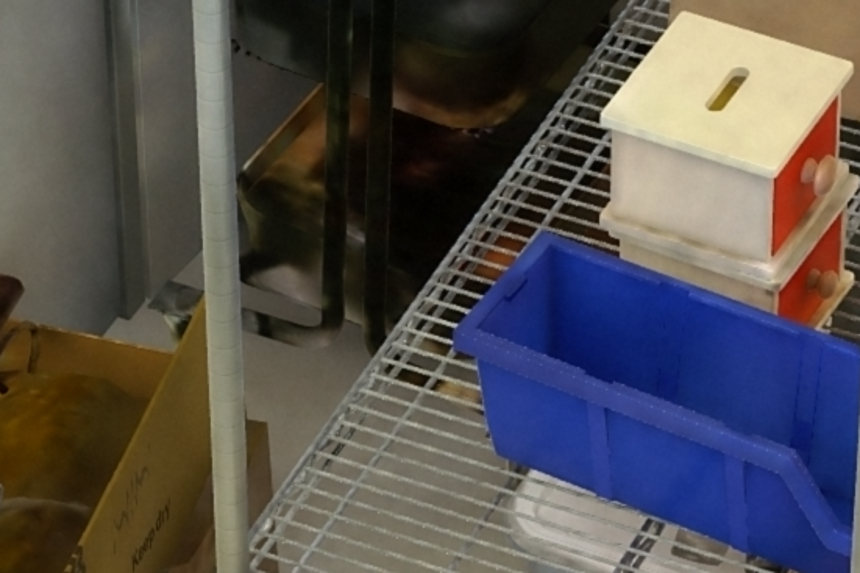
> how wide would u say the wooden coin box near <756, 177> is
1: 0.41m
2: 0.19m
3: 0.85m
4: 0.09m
2
